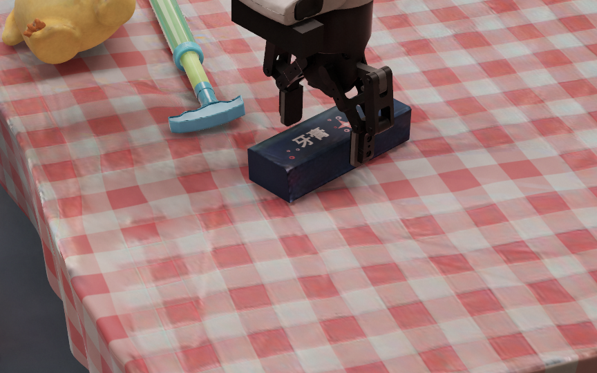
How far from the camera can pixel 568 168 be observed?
5.266 feet

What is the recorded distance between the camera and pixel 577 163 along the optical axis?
5.288 ft

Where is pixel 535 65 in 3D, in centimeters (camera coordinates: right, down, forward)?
(24.5, -12.5, 176.4)

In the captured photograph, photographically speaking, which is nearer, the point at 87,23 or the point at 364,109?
the point at 364,109

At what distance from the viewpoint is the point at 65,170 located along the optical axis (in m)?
1.58

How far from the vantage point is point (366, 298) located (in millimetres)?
1433

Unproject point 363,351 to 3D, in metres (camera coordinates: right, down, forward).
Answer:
(0.052, 0.132, 1.375)

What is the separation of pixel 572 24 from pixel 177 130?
18.68 inches

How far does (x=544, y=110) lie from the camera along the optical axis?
1.69 m

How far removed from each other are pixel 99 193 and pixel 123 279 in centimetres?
13.2

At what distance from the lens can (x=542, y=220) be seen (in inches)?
60.38

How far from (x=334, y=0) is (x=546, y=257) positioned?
29.0 cm

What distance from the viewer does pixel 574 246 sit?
4.926 ft

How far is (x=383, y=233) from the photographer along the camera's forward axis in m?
1.51

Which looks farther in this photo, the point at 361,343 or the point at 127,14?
the point at 127,14

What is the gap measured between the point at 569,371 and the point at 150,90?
1.795 ft

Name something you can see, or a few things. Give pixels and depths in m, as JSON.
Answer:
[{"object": "dark blue box", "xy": [323, 137], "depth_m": 1.569}, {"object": "green water gun", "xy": [169, 23], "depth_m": 1.766}]

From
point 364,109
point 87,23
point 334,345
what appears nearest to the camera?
point 334,345
